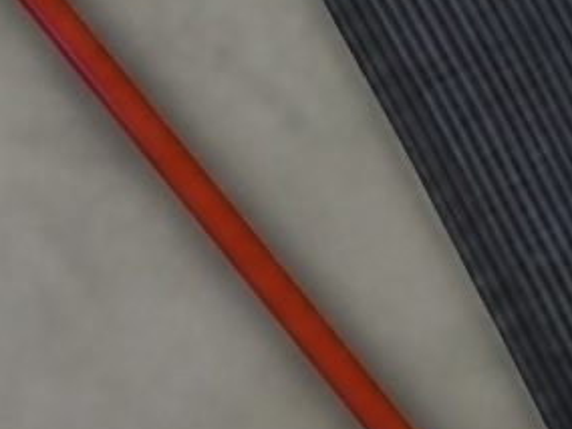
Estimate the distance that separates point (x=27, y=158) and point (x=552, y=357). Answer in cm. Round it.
12cm

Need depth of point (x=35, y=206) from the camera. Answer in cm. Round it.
115cm

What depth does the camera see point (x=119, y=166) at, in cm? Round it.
115cm

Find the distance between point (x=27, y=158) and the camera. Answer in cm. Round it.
116cm

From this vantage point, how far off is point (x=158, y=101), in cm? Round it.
116cm

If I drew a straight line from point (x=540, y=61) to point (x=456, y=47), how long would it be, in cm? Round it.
2cm

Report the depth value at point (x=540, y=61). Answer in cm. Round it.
115cm

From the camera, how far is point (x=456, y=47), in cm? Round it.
115cm

